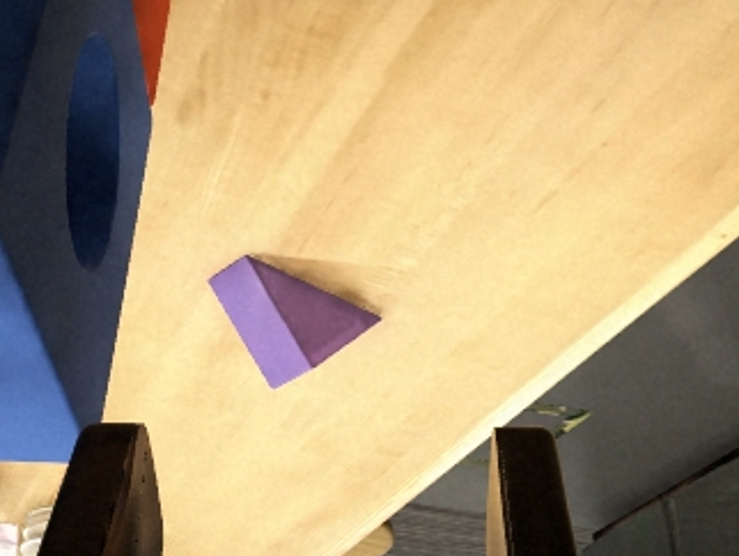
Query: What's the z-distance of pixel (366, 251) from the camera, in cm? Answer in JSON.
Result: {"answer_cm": 61.6}
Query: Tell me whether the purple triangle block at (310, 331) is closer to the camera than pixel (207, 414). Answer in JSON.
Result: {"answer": true}
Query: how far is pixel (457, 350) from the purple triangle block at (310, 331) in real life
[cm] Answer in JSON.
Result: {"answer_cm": 12.4}
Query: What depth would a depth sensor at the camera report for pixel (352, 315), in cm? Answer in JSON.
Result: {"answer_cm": 65.9}
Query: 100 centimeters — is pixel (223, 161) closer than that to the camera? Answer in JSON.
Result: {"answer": true}
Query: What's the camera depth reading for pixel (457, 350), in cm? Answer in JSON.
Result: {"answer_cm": 71.3}
